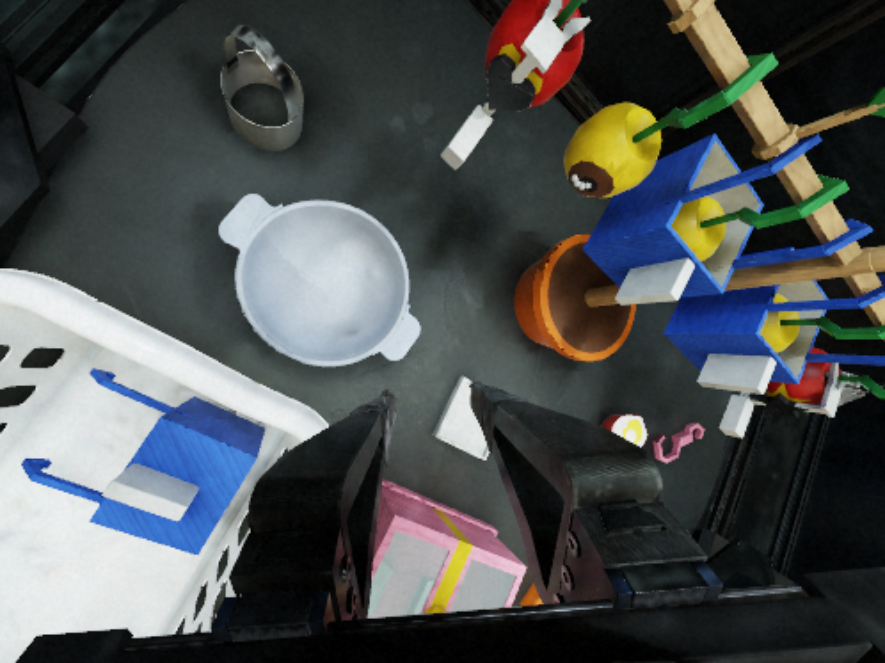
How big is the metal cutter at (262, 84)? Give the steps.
True size ≈ 7.6 cm
Opposite edges: (262, 35), (262, 149)
Size in pixels = 149 - 35 = 114 px
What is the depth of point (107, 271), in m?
0.24
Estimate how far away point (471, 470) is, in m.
0.34
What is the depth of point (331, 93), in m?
0.30
